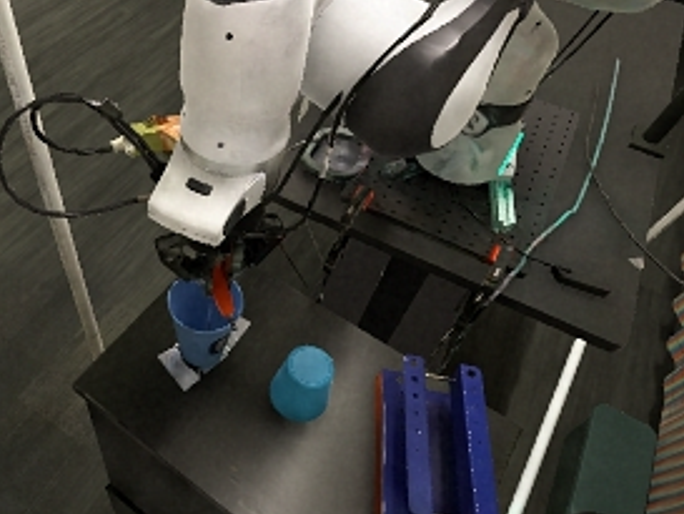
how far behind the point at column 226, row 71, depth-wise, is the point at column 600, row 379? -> by 70.1 in
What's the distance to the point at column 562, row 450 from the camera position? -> Depth: 75.7 in.
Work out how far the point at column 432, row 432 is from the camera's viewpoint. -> The camera is 30.0 in from the point at column 432, row 432.
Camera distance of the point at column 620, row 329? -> Maybe 36.6 in.
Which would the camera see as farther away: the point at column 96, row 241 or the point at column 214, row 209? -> The point at column 96, row 241 is further.
